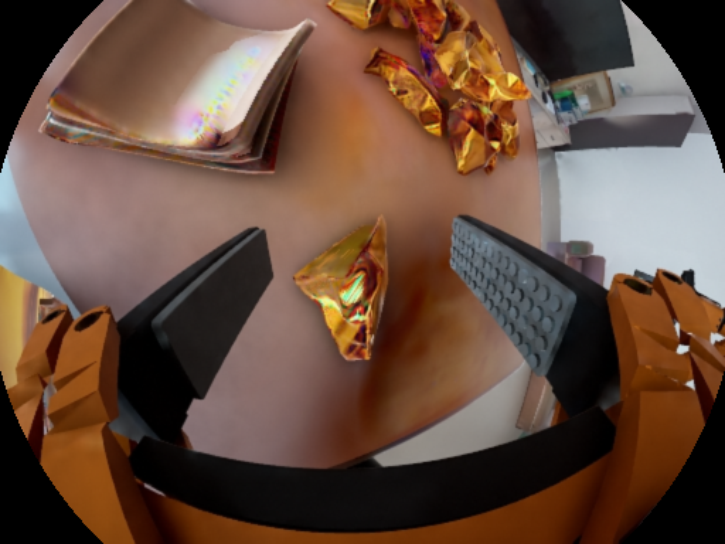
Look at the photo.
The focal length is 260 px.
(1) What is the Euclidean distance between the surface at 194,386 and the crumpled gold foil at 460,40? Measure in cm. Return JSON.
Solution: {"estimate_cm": 32}
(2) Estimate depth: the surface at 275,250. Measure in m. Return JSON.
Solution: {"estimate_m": 0.16}
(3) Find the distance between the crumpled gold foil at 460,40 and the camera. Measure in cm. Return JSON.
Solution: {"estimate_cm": 17}
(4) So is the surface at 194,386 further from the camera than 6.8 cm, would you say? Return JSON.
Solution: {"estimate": false}
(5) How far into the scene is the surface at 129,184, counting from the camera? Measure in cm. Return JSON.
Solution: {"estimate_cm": 10}
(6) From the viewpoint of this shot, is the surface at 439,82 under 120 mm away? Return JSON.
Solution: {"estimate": false}
